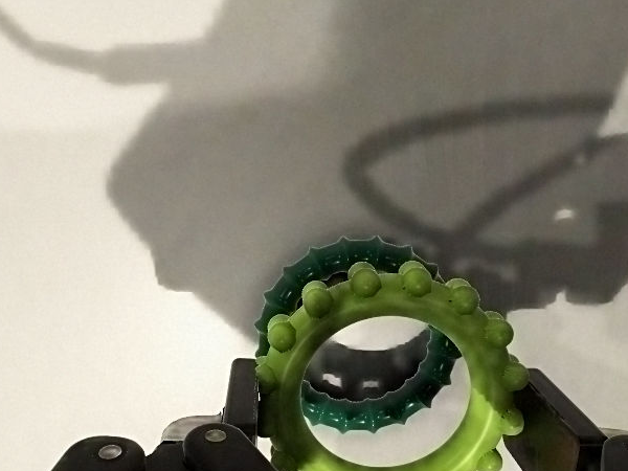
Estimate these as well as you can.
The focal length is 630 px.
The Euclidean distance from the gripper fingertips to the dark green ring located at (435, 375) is 3 centimetres.
